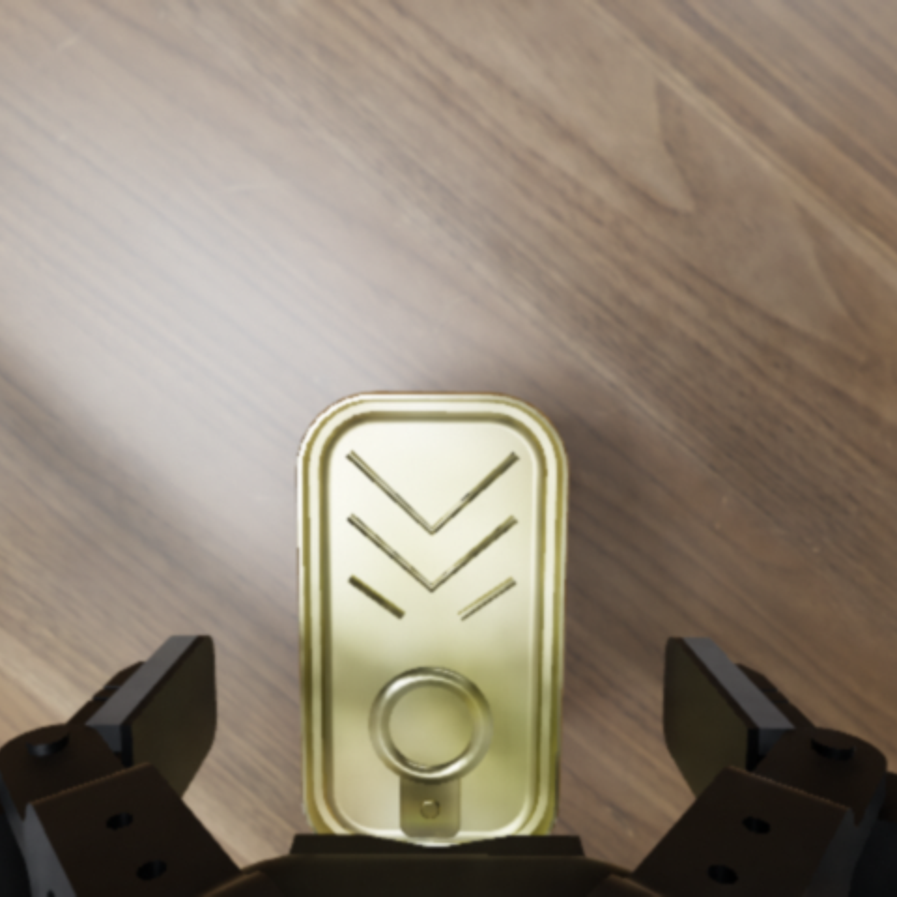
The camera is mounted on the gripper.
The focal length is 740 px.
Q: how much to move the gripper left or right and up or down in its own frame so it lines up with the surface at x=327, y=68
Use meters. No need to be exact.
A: left: 0.03 meters / up: 0.15 meters
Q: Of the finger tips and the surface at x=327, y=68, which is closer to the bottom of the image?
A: the finger tips
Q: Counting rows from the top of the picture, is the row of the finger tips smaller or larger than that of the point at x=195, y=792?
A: smaller
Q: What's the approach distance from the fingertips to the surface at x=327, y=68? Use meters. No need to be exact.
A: ~0.10 meters
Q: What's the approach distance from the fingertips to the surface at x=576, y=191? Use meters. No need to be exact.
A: ~0.09 meters
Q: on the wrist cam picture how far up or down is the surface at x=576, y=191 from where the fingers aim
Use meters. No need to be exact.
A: up: 0.11 meters
